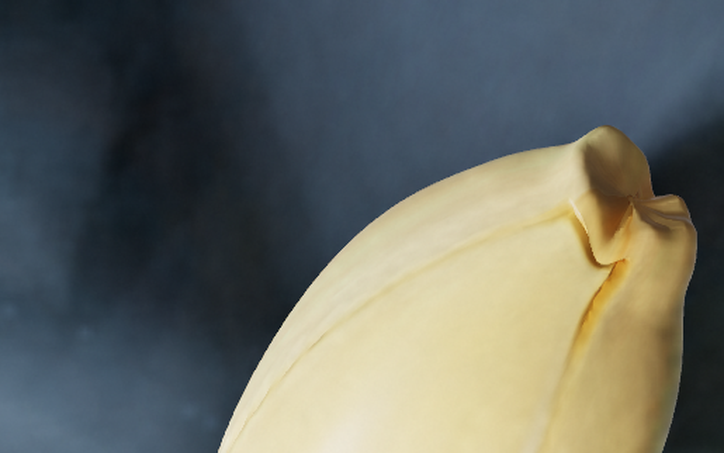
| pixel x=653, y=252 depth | 11.1 cm |
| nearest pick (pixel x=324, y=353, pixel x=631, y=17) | Pixel x=324, y=353 |
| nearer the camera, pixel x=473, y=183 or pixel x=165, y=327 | Pixel x=473, y=183 |
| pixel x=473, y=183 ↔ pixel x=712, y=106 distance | 4.1 cm |
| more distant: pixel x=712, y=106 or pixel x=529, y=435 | Pixel x=712, y=106 |
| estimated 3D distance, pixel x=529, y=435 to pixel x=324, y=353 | 1.5 cm |
